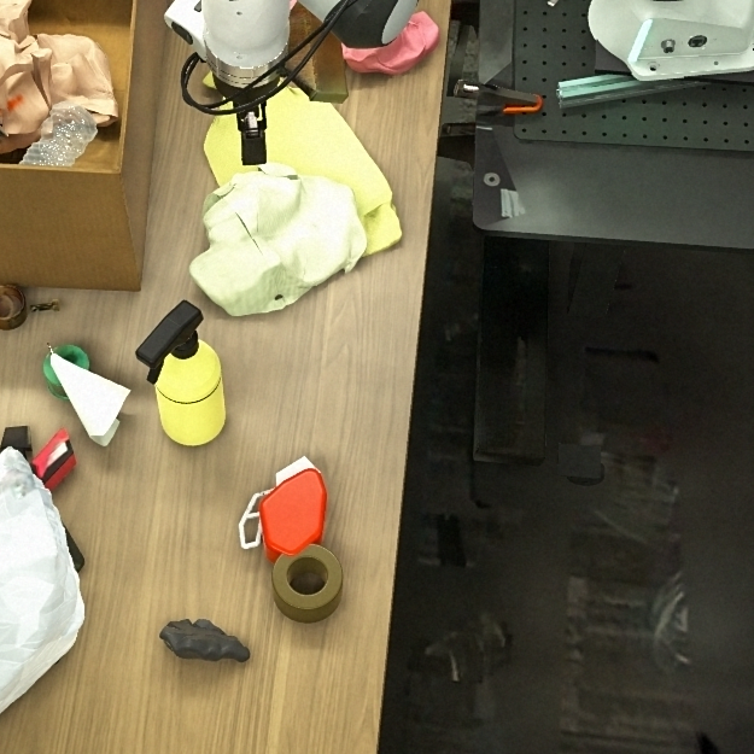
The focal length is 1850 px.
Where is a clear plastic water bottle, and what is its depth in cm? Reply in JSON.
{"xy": [59, 142], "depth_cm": 229.1}
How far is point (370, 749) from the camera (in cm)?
203.3
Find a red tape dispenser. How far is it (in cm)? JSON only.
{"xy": [287, 539], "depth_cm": 208.2}
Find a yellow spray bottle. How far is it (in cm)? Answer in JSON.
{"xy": [177, 366], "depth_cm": 204.1}
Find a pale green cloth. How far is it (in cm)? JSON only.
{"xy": [268, 220], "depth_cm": 222.4}
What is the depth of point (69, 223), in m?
2.136
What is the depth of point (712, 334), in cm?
301.5
